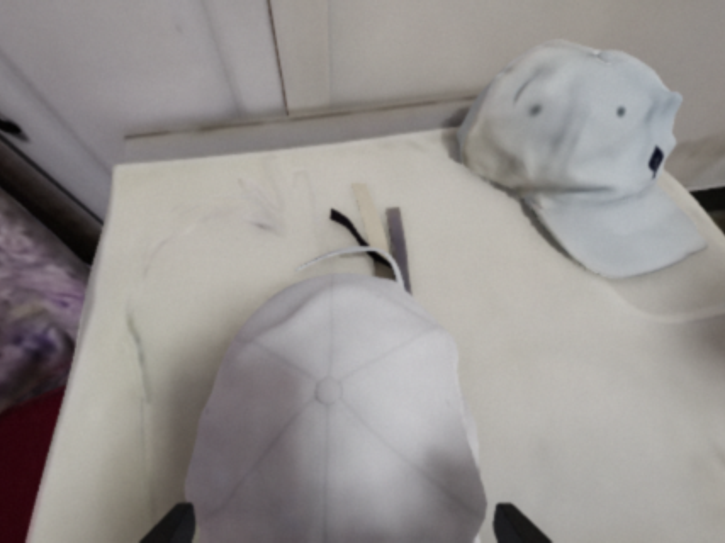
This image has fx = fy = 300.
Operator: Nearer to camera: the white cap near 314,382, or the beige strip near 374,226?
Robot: white cap
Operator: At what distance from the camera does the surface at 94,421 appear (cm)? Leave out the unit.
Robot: 23.7
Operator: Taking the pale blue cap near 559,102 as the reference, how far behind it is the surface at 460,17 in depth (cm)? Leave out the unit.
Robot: 10.3
